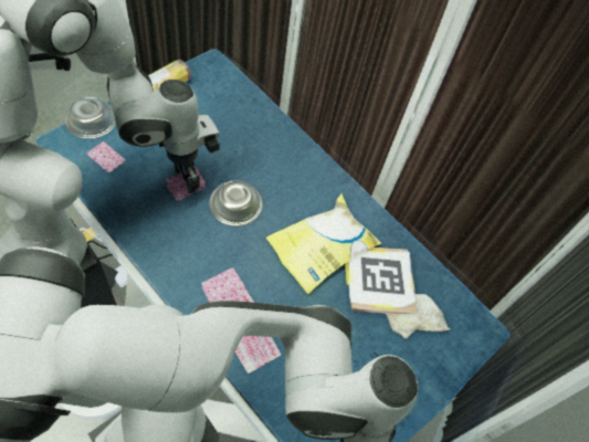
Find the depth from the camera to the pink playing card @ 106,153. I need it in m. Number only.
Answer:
1.61
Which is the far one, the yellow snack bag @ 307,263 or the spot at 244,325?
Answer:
yellow snack bag @ 307,263
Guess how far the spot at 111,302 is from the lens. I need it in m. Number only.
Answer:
1.67
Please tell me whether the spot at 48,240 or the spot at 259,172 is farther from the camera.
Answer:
spot at 259,172
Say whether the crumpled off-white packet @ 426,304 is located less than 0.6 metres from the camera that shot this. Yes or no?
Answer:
No
